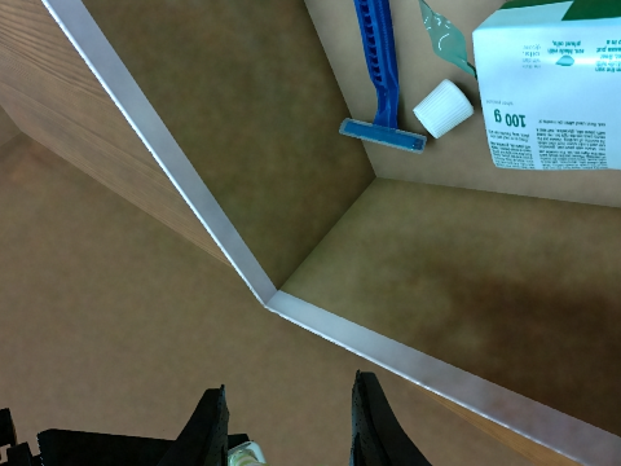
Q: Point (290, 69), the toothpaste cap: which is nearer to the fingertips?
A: Of the toothpaste cap and point (290, 69), the fingertips are closer to the toothpaste cap.
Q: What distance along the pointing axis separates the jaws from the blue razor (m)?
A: Depth-wise, along the approach, the blue razor lies in front of the fingers by 0.126 metres.
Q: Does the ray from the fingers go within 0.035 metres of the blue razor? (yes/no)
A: No.
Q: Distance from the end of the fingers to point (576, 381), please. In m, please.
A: Measured from the fingertips, point (576, 381) is 0.095 metres away.
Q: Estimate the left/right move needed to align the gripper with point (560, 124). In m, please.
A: With respect to the gripper tips, the lateral displacement of point (560, 124) is 0.085 metres to the right.
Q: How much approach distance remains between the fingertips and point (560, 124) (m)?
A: The forward distance from the fingertips along the approach axis to point (560, 124) is 0.062 metres.
